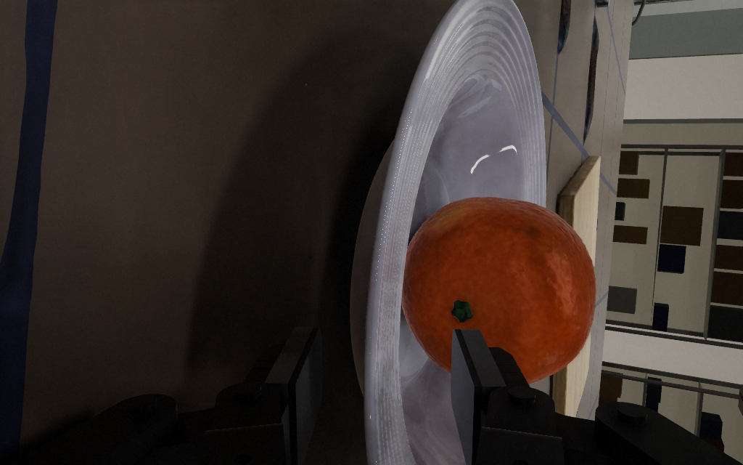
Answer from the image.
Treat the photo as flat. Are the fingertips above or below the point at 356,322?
Below.

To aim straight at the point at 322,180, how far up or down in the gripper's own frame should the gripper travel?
1.8 inches up.

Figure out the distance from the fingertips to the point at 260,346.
About 1.4 inches.

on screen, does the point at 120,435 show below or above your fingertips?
Below.

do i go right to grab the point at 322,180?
No.

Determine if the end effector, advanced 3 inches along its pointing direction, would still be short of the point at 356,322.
No.

